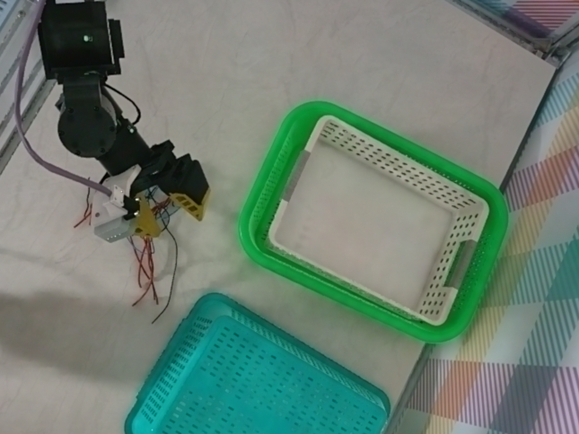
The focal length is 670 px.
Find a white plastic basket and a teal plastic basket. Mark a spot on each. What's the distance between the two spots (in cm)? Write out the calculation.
White plastic basket: at (399, 253), depth ≈ 106.4 cm
Teal plastic basket: at (250, 323), depth ≈ 99.5 cm
Difference in the image plane ≈ 26.0 cm
Depth difference = 106.4 − 99.5 = 6.9 cm
Distance = √(difference in the image plane² + depth difference²) = √(26.0² + 6.9²) = 26.9 cm
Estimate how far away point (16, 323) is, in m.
0.988
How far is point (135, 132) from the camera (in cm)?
76.0
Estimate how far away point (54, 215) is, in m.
1.009
